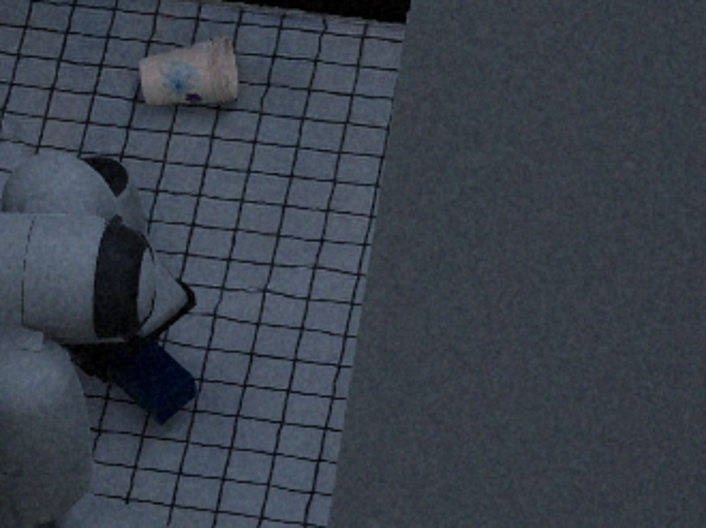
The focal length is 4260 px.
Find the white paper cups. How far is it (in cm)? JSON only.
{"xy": [157, 84], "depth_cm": 466.2}
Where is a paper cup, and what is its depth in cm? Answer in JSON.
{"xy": [229, 71], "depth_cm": 470.8}
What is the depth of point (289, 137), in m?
4.67
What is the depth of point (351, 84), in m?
4.69
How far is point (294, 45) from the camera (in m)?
4.73
